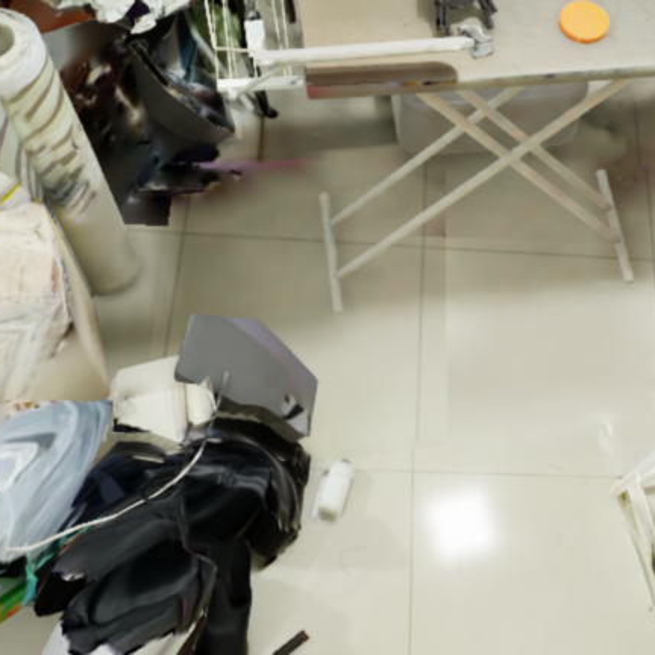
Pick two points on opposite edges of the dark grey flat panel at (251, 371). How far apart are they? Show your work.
Actual size ≈ 20.0 cm
Edge pixels: (232, 415), (270, 330)
Apparent size = √((270 − 232)² + (415 − 330)²) = 93 px
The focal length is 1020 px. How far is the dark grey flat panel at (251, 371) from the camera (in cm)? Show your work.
Depth = focal length × actual size ÷ apparent size = 1020 × 20.0 ÷ 93 = 219.4 cm
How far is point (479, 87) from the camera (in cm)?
178.6
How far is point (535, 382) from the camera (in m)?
2.47
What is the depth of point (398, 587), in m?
2.23
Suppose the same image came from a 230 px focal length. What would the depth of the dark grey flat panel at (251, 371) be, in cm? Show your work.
Depth = focal length × actual size ÷ apparent size = 230 × 20.0 ÷ 93 = 49.5 cm
